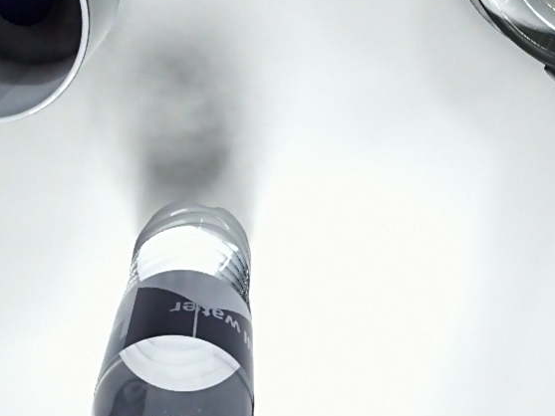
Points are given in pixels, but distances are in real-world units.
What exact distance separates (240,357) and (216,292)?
0.133ft

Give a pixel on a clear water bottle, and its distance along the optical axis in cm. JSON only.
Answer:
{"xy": [199, 362], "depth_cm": 32.6}

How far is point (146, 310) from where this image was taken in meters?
0.361

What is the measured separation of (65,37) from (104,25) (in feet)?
0.176

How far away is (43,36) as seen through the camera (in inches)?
17.35

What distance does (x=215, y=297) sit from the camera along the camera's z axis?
0.376 meters

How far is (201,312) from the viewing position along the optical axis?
35.8 cm

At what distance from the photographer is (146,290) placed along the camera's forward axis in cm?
37.9

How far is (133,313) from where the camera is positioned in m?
0.364

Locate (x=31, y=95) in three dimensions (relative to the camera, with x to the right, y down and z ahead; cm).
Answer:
(-10.6, -4.9, 38.3)

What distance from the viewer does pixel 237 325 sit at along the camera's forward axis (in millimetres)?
369

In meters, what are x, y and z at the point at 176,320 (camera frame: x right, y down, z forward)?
(-0.039, 0.044, 0.348)

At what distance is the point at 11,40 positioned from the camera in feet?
1.447
